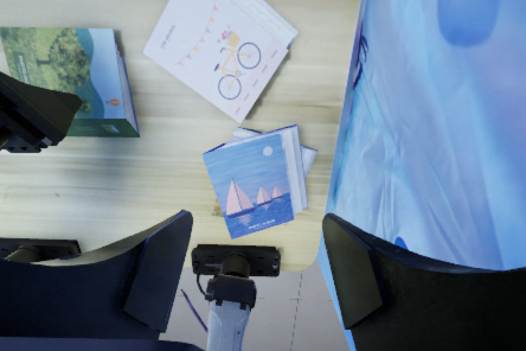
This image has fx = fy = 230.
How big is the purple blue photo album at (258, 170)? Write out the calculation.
Physical size ≈ 17.7 cm
Endpoints: (248, 136), (276, 225)
Apparent size = sqrt((276 - 248)^2 + (225 - 136)^2) = 93 px
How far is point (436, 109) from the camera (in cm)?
20.6
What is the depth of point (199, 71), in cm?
35.1
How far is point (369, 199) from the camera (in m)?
0.36
